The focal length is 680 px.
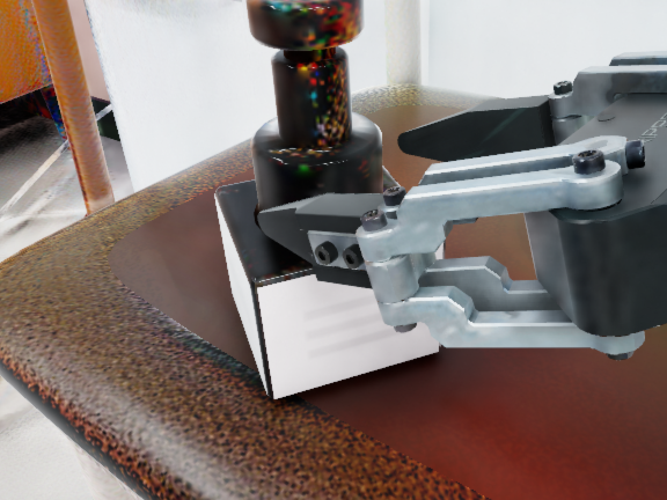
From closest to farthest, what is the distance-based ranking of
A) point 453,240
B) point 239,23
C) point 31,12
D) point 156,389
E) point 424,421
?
point 424,421 → point 156,389 → point 453,240 → point 239,23 → point 31,12

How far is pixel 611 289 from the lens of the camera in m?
0.119

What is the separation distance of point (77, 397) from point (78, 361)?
0.016m

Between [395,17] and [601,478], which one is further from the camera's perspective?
[395,17]

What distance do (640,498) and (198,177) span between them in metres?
0.272

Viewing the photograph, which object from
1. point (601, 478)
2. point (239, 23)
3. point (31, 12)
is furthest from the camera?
point (31, 12)

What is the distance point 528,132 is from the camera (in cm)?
20.8

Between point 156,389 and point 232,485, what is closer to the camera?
point 232,485

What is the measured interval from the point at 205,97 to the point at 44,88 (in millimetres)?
739

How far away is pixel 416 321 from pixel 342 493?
0.285 feet

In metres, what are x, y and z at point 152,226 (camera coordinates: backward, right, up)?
(-0.341, -0.089, 0.012)

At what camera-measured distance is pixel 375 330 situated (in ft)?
0.774

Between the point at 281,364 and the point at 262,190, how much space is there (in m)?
0.058

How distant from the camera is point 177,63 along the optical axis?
2.445 ft

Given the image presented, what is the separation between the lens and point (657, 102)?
0.536ft

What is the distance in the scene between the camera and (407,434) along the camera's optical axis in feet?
0.737

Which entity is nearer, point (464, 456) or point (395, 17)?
point (464, 456)

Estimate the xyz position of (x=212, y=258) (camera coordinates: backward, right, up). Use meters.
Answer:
(-0.315, -0.055, -0.004)

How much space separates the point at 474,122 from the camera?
22.0 cm

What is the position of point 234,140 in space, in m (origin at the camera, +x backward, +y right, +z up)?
(-0.749, -0.107, 0.119)

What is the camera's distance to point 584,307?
0.406ft

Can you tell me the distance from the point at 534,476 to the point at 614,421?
37 mm

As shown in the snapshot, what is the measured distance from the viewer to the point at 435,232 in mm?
135
